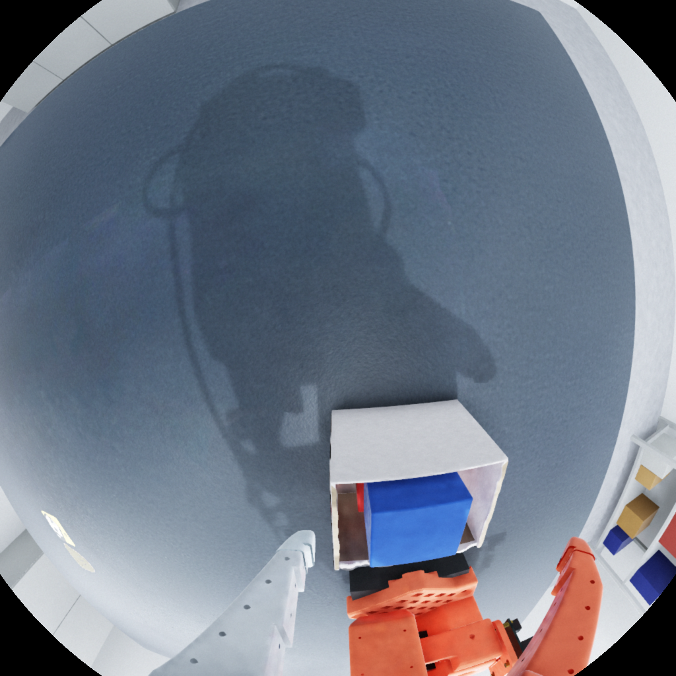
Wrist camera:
**For the surface at (614, 185), what's the left/right correction for the gripper?**
Around 17.5 cm right.

**Before grasping the surface at (231, 260), should you move the gripper right? (Y/N)**
N

**How far must you still advance to be level with the surface at (614, 185)?**
About 4.6 cm, forward only.

**Say whether the surface at (49, 469) is less than 50 cm from the pincer tips. (Y/N)**
Y

**Should the arm shift up or down, in the image from its camera, to be aimed at the surface at (231, 260)?**
Up, in the camera frame.

**How much more must the gripper move forward for its fingers to be level with the surface at (231, 260)?**
I'd say 4.9 cm.

